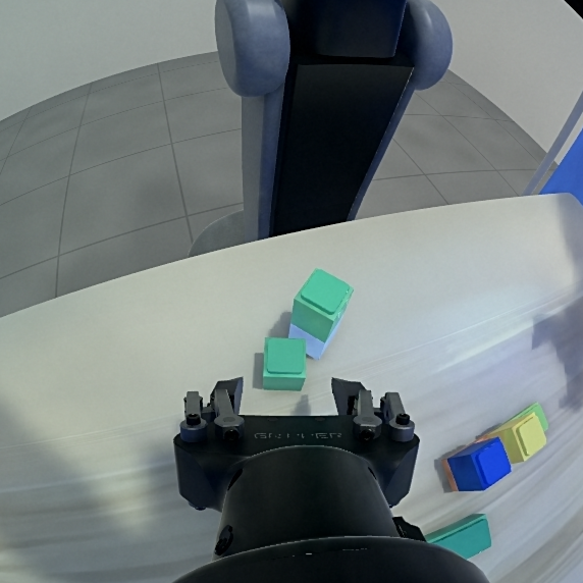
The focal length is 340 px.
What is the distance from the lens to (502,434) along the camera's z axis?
0.754 ft

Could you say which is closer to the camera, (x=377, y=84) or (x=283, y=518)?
(x=283, y=518)

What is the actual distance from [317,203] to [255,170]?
0.127 meters

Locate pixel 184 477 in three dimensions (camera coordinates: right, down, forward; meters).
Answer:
(-0.037, 0.066, 0.104)

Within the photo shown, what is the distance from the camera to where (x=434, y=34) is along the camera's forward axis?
29.8 cm

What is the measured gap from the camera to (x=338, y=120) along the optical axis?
1.292 ft

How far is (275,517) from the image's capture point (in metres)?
0.058

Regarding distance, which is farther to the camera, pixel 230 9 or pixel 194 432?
pixel 230 9

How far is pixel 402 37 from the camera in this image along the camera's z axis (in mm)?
331

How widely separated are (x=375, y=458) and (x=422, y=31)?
1.422 ft

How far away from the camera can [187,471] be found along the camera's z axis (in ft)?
0.338

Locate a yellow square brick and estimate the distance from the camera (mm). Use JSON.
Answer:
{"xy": [521, 430], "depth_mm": 213}

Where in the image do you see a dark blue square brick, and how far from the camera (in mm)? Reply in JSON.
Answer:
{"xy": [474, 466], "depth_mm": 204}

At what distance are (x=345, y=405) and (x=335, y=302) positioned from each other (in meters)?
0.075

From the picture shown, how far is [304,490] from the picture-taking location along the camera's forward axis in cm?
6.6

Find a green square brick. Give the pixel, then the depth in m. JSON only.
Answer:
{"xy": [283, 362], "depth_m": 0.243}

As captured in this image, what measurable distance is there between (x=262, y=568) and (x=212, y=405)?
0.130 metres

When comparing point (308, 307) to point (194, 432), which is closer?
point (194, 432)

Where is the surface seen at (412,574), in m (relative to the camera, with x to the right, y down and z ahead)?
(0.016, 0.035, 0.031)

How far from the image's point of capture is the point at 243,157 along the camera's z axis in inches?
22.12
